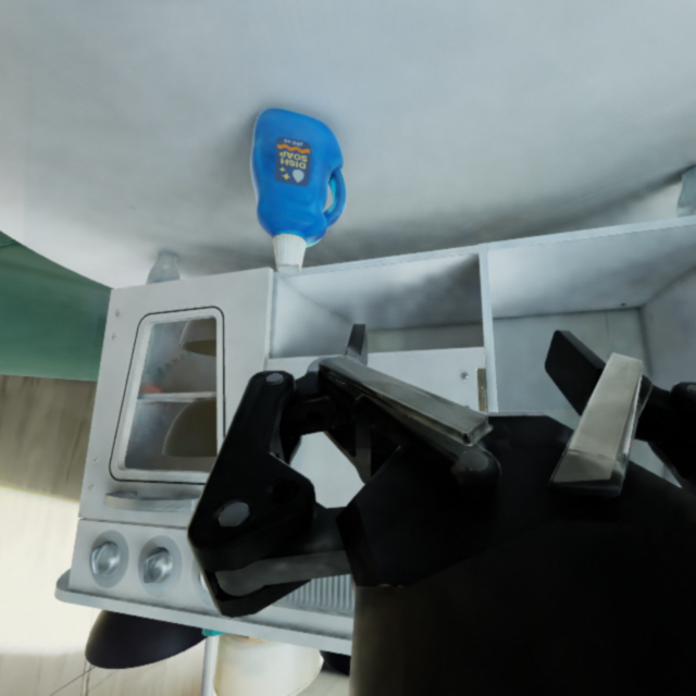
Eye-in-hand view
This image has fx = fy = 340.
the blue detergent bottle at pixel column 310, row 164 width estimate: 7 centimetres
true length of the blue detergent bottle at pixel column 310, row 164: 10 centimetres
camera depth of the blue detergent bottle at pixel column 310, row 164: 26 centimetres
